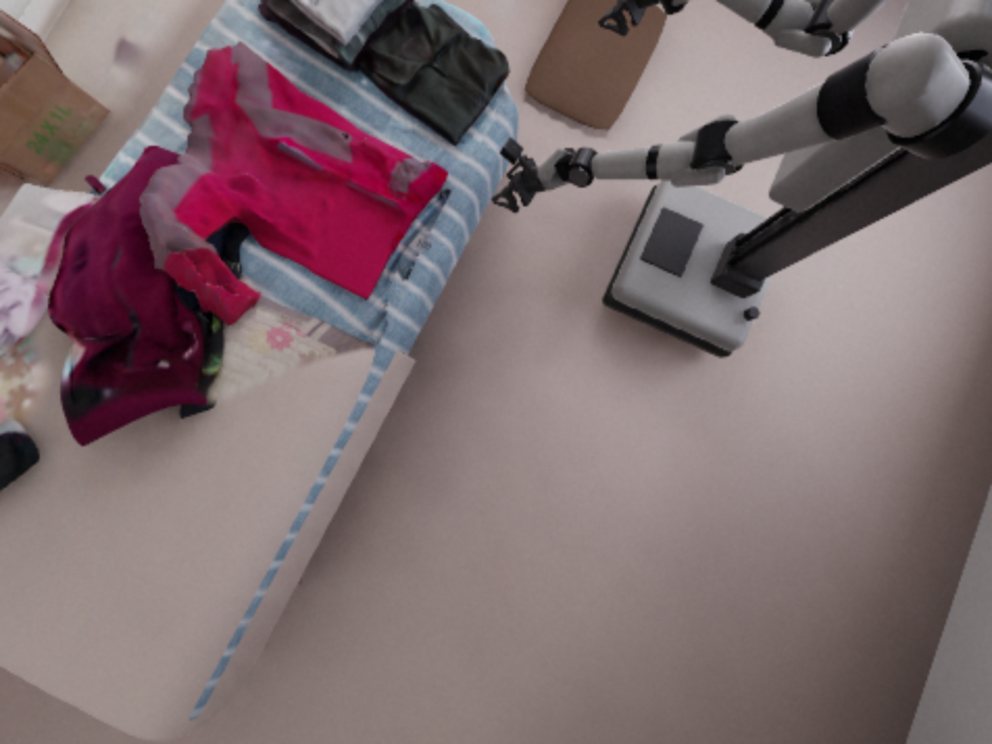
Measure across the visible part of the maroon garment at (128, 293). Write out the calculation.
True size ≈ 29.2 cm
Endpoints: (48, 308), (176, 285)
Apparent size = √((176 − 48)² + (308 − 285)²) = 130 px
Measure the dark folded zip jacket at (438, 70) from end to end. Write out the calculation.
True size ≈ 34.6 cm
Endpoints: (387, 32), (486, 106)
Apparent size = √((486 − 387)² + (106 − 32)²) = 124 px
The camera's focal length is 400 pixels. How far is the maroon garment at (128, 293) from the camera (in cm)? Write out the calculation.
Distance = focal length × true size / apparent size = 400 × 29.2 / 130 = 89.8 cm
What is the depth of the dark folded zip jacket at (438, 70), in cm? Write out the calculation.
Distance = focal length × true size / apparent size = 400 × 34.6 / 124 = 111.6 cm
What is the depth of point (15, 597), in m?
0.944
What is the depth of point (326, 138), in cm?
106.9
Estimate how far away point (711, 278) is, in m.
1.328
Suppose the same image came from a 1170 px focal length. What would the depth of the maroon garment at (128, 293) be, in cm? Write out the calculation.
Distance = focal length × true size / apparent size = 1170 × 29.2 / 130 = 262.8 cm
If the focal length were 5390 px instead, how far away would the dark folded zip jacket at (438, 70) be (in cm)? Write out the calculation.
Distance = focal length × true size / apparent size = 5390 × 34.6 / 124 = 1504.0 cm
